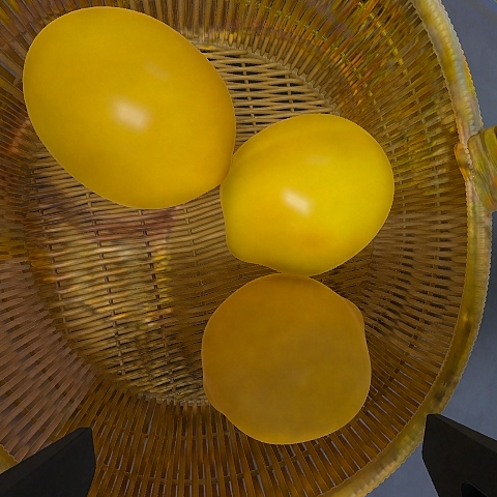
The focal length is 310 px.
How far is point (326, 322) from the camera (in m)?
0.123
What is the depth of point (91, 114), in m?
0.101
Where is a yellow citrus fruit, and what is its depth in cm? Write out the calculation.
Location: (281, 347)
Edges: (285, 273), (285, 444)
Apparent span = 444 − 273 = 171 px
True span ≈ 7.0 cm
Distance from the camera = focal length × true span / apparent span = 310 × 7.0 / 171 = 12.7 cm
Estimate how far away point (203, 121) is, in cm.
11.3
